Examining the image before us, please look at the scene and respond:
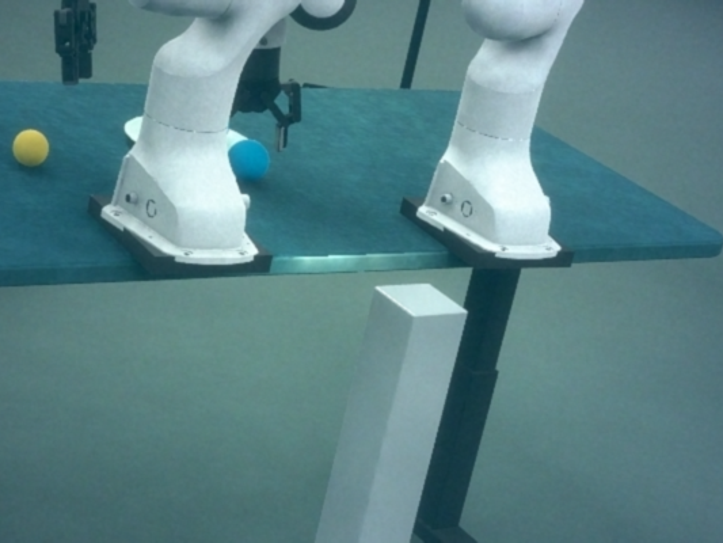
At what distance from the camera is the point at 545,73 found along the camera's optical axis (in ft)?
9.384

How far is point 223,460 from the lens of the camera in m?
3.707

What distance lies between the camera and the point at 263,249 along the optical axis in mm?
2632

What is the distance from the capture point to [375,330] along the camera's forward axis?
2.613 meters

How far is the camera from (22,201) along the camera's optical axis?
8.788 feet

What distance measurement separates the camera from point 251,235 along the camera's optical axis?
108.08 inches

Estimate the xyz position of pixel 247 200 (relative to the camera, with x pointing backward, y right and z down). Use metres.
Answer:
(-2.645, -0.149, -0.093)

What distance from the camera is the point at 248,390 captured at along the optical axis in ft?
13.171

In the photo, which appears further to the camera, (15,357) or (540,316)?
(540,316)

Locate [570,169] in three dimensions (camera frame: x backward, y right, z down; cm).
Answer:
(-336.0, 34.7, -17.0)

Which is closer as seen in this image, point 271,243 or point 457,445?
point 271,243

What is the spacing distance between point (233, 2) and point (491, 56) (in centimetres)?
47.7

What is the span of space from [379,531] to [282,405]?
1323mm

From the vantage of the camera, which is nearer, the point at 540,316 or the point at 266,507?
the point at 266,507

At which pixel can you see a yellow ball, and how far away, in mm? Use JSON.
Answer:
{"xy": [31, 150], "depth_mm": 2781}

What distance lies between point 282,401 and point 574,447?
60.3 cm

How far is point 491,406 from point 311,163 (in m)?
1.240

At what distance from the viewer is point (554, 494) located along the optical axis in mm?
3871
